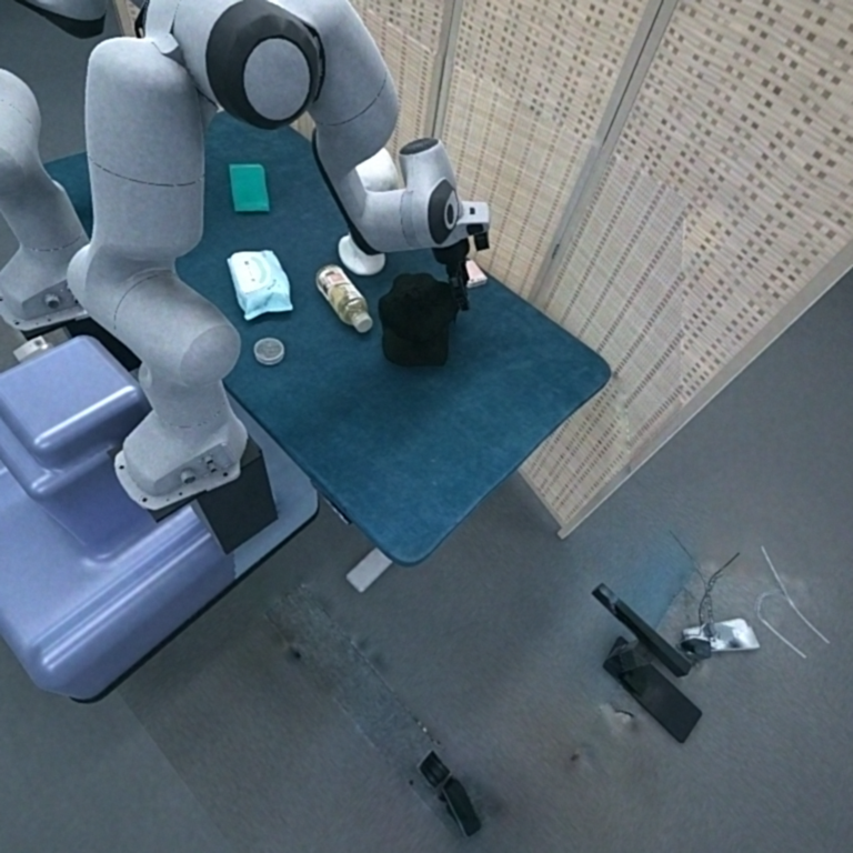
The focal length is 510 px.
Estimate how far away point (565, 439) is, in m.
1.528
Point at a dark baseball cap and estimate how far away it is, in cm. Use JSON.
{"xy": [409, 333], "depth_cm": 114.9}
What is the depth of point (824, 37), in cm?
69.8
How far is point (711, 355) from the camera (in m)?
1.021
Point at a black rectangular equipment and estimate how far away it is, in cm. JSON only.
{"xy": [625, 665], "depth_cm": 149.7}
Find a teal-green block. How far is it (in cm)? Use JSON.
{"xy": [241, 179], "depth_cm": 136.5}
